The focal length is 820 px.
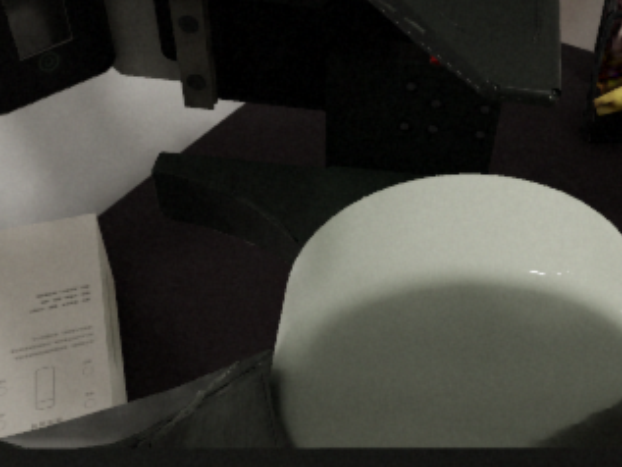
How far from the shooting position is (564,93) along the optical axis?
2.538 ft

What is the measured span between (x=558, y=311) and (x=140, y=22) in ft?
0.585

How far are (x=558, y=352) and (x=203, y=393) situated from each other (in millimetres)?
48

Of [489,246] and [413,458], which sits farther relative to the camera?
[489,246]

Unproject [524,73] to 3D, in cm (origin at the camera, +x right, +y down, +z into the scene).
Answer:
(3.4, -2.6, 12.8)

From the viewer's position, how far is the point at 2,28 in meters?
0.227

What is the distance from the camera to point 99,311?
1.651ft

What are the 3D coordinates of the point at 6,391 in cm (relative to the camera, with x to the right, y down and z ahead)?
(-15.7, 8.2, 46.5)

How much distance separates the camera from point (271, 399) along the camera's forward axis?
0.127 meters

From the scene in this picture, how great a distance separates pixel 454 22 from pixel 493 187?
1.42 inches

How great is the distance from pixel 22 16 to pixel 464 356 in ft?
0.593

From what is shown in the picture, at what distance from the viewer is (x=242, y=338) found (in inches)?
22.43

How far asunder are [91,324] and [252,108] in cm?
32.7

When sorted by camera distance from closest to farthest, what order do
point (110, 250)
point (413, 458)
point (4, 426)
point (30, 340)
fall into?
point (413, 458), point (4, 426), point (30, 340), point (110, 250)

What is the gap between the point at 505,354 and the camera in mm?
113

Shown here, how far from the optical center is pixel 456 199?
0.374 ft

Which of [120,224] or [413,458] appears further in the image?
[120,224]

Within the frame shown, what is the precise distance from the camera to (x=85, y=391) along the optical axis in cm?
46.2

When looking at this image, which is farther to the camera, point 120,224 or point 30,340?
point 120,224

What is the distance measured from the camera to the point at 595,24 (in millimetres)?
1895

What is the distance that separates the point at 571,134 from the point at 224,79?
1.770ft

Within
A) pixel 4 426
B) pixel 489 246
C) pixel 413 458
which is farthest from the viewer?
pixel 4 426

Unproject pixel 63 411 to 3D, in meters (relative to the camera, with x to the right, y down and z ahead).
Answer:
(-0.125, 0.091, 0.454)
